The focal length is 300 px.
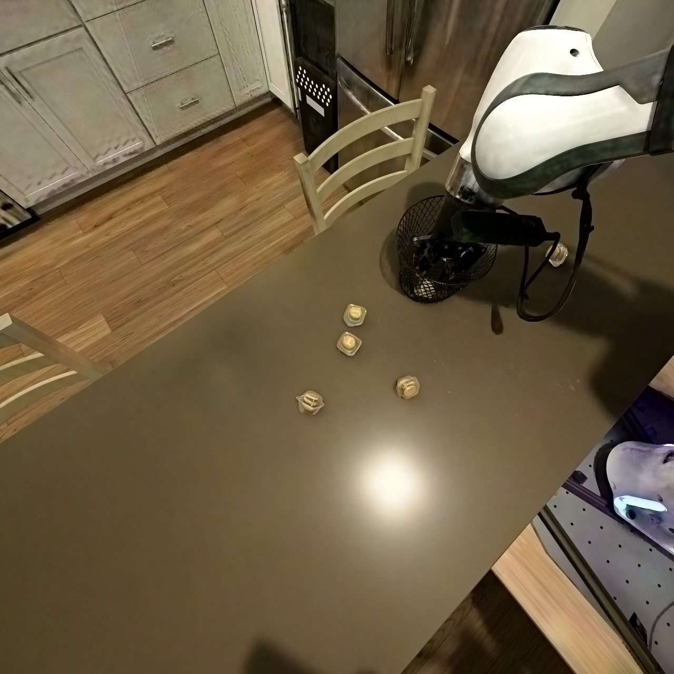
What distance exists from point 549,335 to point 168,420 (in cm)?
71.5

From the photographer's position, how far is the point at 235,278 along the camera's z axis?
171.3cm

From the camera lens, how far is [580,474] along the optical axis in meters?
0.613

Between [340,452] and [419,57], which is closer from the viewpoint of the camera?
[340,452]

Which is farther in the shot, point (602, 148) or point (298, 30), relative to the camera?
point (298, 30)

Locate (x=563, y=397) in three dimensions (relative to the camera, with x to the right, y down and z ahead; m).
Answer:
(0.395, 0.106, 0.521)

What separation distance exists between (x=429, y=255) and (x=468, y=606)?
135.6 centimetres

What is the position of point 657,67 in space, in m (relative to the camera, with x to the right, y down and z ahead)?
(0.216, -0.182, 0.201)

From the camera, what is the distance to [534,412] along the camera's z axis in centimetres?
51.3

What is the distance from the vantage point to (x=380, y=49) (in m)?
1.117

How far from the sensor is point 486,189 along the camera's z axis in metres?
0.320

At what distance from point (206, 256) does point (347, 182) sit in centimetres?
97.3

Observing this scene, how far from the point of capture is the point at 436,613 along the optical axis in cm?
41.4

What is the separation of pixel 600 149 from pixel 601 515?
0.703m

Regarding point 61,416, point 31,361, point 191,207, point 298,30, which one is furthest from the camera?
point 191,207

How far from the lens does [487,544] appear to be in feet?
1.451

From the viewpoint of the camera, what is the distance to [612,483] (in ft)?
1.902
